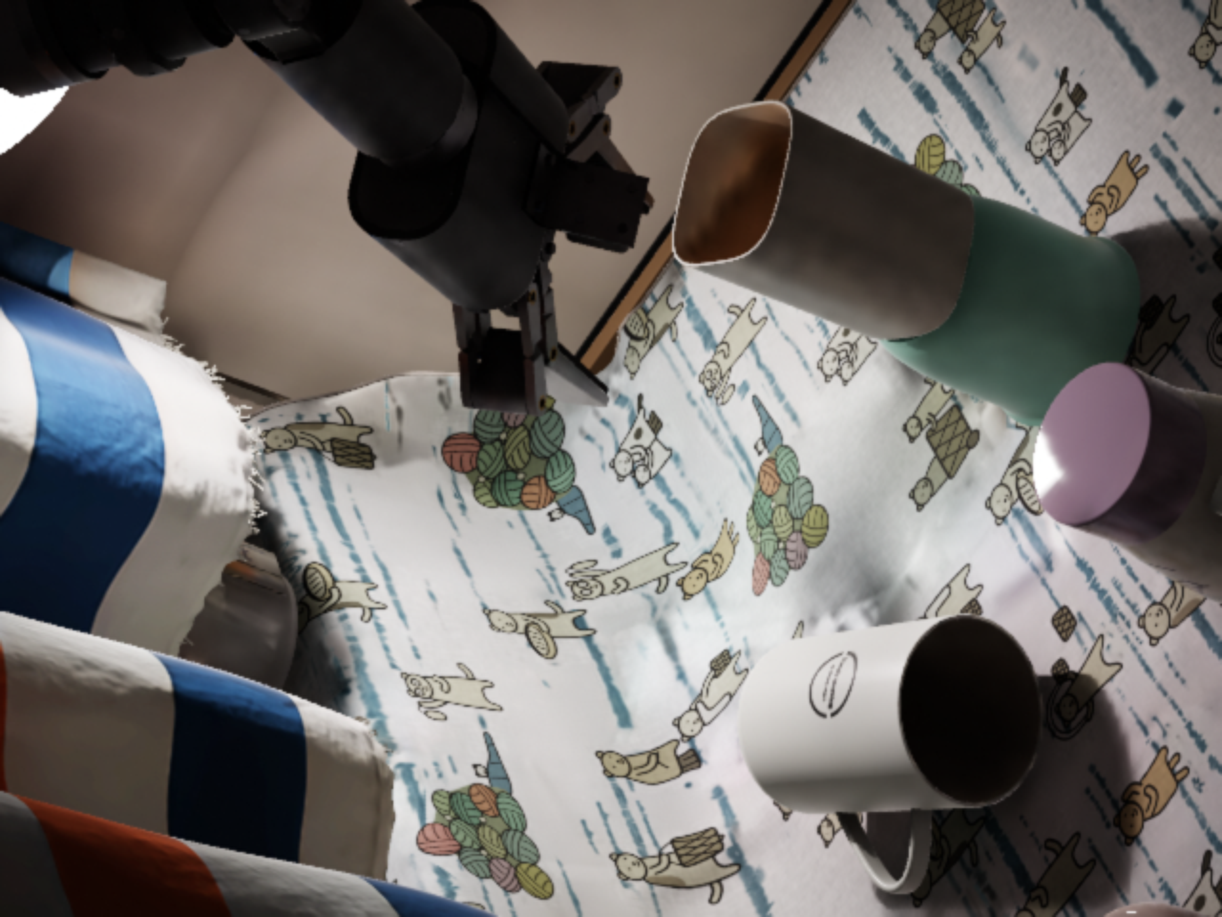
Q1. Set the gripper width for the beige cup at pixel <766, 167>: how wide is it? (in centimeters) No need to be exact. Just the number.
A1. 8

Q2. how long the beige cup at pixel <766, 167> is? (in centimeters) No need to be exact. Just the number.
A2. 12

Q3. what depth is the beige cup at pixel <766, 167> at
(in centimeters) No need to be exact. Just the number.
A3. 163

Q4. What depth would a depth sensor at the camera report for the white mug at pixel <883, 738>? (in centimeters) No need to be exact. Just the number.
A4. 159

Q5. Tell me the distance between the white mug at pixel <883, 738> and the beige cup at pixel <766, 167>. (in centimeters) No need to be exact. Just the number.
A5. 24

